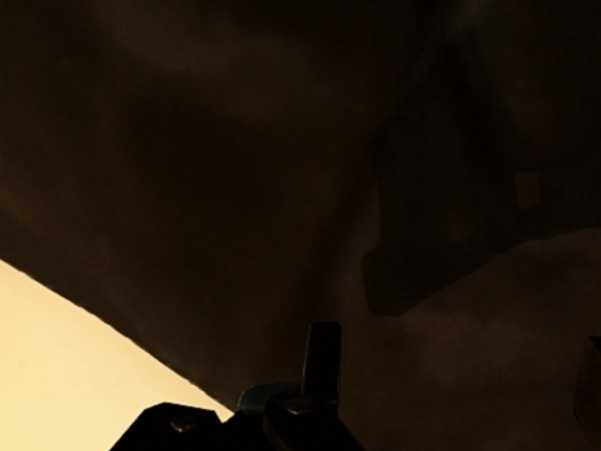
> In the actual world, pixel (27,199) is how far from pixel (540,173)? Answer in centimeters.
The straight-line distance between pixel (27,199) and pixel (540,173) is 11.9 cm.
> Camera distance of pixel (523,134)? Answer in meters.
The distance from the camera to pixel (523,134) is 0.147 m.
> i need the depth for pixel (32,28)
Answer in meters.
Looking through the camera, pixel (32,28) is about 0.138 m away.
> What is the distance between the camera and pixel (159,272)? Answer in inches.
The range from the camera to pixel (159,272) is 7.0 in.
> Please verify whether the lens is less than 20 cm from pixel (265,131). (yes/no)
yes
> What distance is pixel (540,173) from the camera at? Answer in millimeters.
The distance from the camera to pixel (540,173) is 152 mm.
